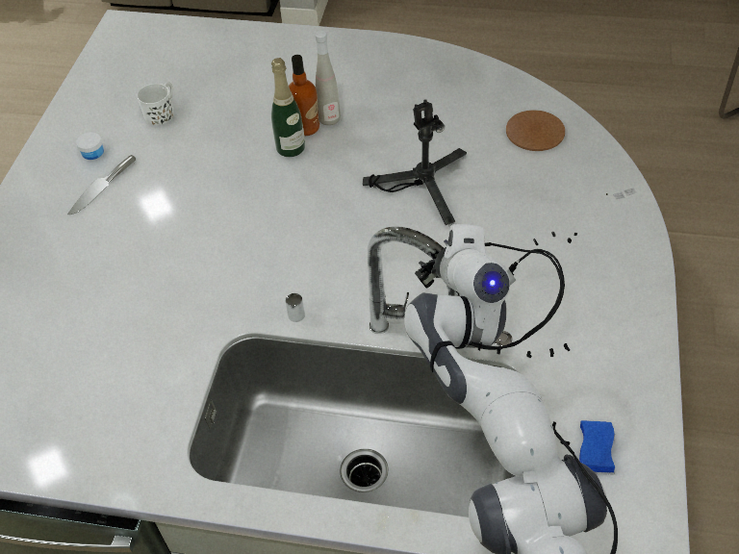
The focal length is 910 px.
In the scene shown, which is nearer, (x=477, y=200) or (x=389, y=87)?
(x=477, y=200)

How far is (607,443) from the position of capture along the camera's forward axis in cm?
198.5

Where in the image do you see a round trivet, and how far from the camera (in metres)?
[524, 135], 2.656 metres

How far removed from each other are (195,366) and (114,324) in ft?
0.854

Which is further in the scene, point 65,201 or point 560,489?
point 65,201

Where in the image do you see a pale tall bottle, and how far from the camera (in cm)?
[331,102], 266.9 cm

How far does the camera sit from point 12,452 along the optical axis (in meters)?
2.069

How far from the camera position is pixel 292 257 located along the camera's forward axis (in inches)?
94.82

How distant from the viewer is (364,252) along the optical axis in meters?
2.408

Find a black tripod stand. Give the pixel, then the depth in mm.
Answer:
(425, 128), 2370 mm

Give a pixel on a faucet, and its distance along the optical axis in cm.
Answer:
[372, 255], 202.6 cm

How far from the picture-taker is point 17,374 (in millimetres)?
2206

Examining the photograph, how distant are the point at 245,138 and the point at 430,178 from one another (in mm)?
603

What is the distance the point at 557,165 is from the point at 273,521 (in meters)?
1.294

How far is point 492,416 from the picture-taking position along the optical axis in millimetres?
1457

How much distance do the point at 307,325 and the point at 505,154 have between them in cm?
81.2

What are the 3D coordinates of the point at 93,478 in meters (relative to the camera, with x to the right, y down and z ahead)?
(-0.613, 0.448, 2.017)

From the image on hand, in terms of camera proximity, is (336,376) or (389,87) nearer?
(336,376)

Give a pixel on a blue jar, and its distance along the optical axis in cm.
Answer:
(93,142), 266.1 cm

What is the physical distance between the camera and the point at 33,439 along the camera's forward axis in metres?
2.089

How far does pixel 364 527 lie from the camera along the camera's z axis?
1.914 metres

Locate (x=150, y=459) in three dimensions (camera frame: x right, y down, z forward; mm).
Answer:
(-492, 410, 2041)

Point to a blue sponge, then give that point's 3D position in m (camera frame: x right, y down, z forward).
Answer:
[602,459], at (0.504, 0.394, 1.962)
